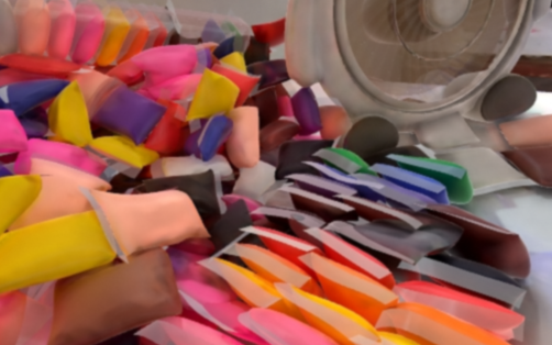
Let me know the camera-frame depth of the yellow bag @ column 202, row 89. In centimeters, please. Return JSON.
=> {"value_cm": 29.9}
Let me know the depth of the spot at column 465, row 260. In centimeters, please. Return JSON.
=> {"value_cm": 17.4}
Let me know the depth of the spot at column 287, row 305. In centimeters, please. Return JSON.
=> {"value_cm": 17.0}
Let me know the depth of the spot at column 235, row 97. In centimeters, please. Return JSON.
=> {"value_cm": 33.9}
